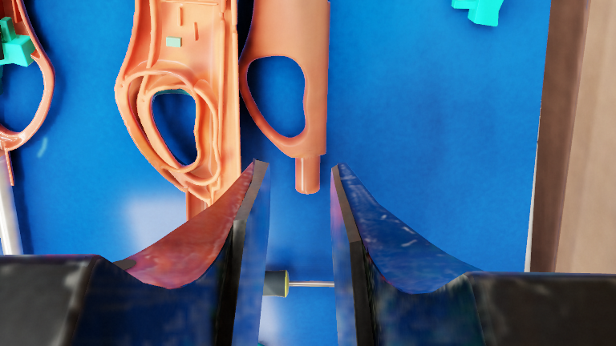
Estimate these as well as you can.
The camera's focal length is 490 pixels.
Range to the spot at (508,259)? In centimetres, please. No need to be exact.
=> 26
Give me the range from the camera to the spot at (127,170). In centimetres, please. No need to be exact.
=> 24
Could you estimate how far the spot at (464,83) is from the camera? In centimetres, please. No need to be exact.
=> 21
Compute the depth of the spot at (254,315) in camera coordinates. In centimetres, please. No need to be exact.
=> 12
